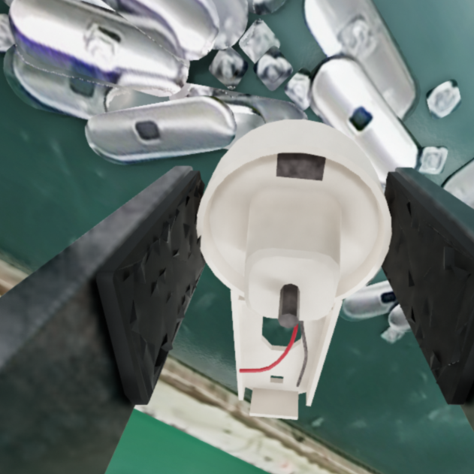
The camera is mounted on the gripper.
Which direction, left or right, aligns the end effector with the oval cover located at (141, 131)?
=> To bring the tool in line with the oval cover located at (141, 131), nudge it left.
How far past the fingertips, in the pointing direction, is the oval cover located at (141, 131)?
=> In the pointing direction, the distance still to close between the jaws and the oval cover located at (141, 131) is 1.9 inches.
